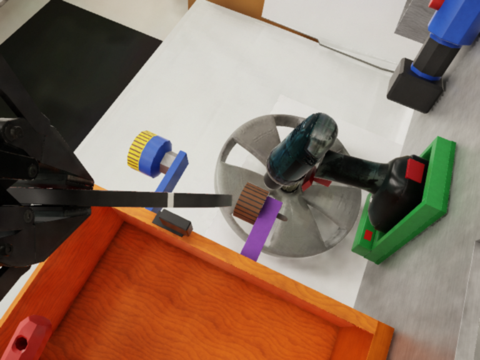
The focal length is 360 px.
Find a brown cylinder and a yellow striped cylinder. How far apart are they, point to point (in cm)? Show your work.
Brown cylinder: pixel (252, 204), depth ~ 37.6 cm
Yellow striped cylinder: pixel (142, 157), depth ~ 39.2 cm
Difference in the image plane ~ 13.0 cm
Depth difference = 39.2 - 37.6 = 1.6 cm
Straight-line distance = sqrt(difference in the image plane**2 + depth difference**2) = sqrt(13.0**2 + 1.6**2) = 13.1 cm
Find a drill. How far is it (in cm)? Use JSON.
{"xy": [397, 178], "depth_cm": 38.2}
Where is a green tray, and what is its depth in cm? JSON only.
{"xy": [377, 251], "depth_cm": 44.0}
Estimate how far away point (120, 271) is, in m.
0.46
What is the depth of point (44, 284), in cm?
36.5
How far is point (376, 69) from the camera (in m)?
1.47
